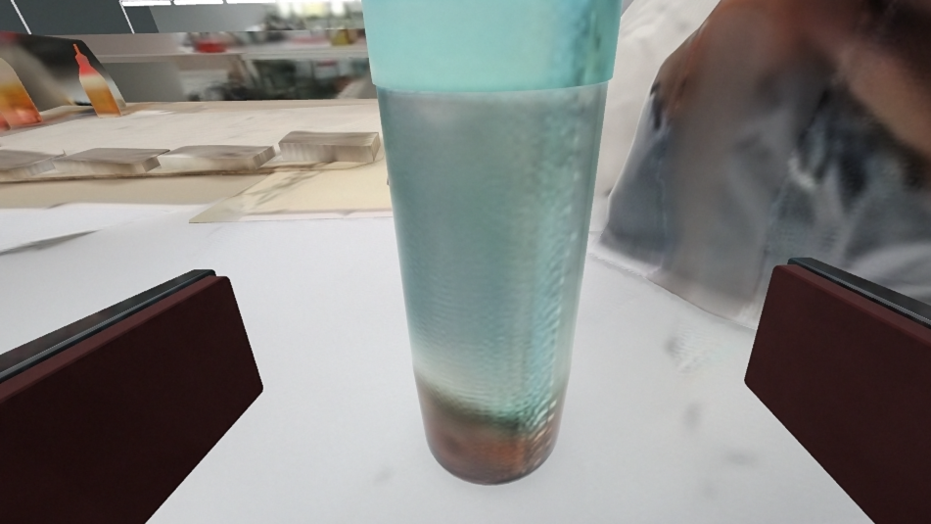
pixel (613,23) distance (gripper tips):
0.090 meters.
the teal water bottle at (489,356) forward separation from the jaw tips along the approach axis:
0.059 meters.
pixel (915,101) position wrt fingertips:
Right 0.198 meters; up 0.043 meters; forward 0.158 meters.
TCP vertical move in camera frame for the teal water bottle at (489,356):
Down.
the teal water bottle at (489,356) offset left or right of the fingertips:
Left 0.004 meters.
